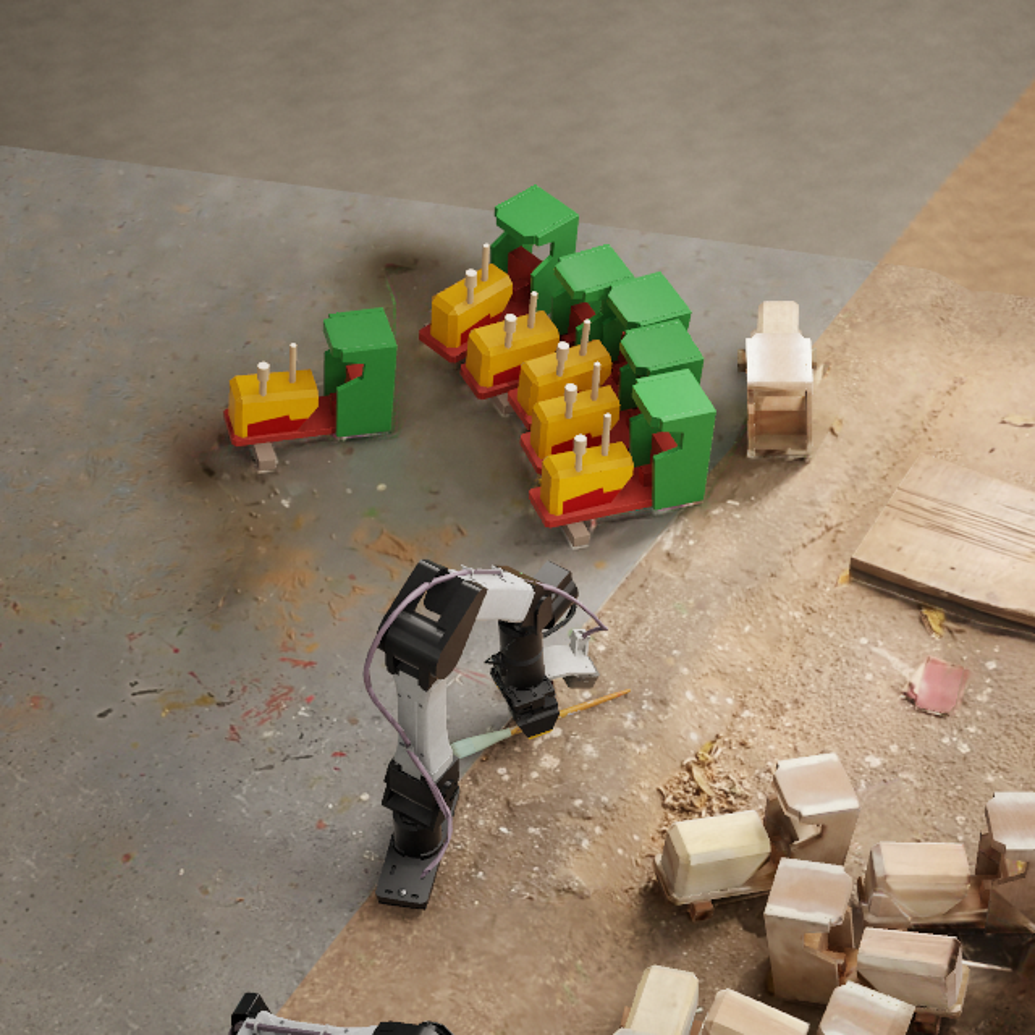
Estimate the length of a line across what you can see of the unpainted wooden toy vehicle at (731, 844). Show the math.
True size ≈ 28.7 cm
Opposite edges: (654, 874), (856, 796)
Apparent size = √((856 − 654)² + (874 − 796)²) = 217 px
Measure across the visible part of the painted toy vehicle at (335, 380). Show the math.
True size ≈ 28.1 cm
Opposite edges: (223, 417), (396, 360)
Apparent size = √((396 − 223)² + (417 − 360)²) = 182 px
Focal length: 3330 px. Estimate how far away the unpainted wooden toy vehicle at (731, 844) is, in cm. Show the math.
Distance = focal length × true size / apparent size = 3330 × 28.7 / 217 = 440.4 cm
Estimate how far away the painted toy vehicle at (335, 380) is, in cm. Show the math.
Distance = focal length × true size / apparent size = 3330 × 28.1 / 182 = 514.1 cm
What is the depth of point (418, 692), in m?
4.115
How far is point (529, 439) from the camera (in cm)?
485.1
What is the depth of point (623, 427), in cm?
487.9
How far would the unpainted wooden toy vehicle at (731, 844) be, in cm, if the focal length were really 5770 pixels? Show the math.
Distance = focal length × true size / apparent size = 5770 × 28.7 / 217 = 763.1 cm
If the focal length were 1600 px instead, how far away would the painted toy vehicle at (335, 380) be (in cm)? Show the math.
Distance = focal length × true size / apparent size = 1600 × 28.1 / 182 = 247.0 cm
